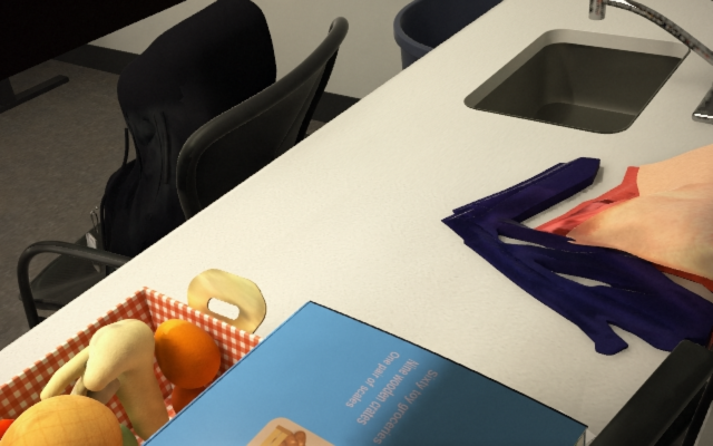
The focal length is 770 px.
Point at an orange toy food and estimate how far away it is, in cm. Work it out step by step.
Position in the image: (198, 352)
Edge pixels: (158, 327), (211, 380)
Apparent size = √((211 - 158)² + (380 - 327)²) = 75 px
Actual size ≈ 6.0 cm
Distance = focal length × actual size / apparent size = 770 × 6.0 / 75 = 61.6 cm
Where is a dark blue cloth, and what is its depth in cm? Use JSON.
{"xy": [642, 292], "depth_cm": 75.3}
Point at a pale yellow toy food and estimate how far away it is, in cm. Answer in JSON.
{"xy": [116, 357], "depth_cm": 55.2}
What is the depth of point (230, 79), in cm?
122.0
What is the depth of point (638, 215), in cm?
78.6
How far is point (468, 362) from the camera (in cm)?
70.4
